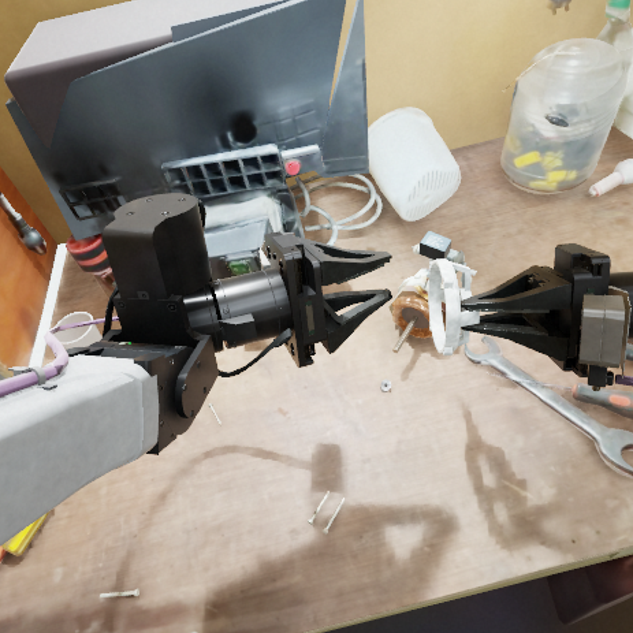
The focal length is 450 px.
Please report the distance between the lens and the white spoked wheel at 454,311. (in centimeters) Round it.
=> 39 centimeters
Assess if the spot at pixel 168,166 is at a larger distance from the camera than the spot at pixel 105,239. Answer yes or no.
=> yes
The dark grey panel at 122,107 is how far from the camera? (in centimeters) Round it.
=> 53 centimeters
What's the depth of the steel open-end spanner at 604,442 in this frame? (in centimeters) Round it.
=> 53 centimeters
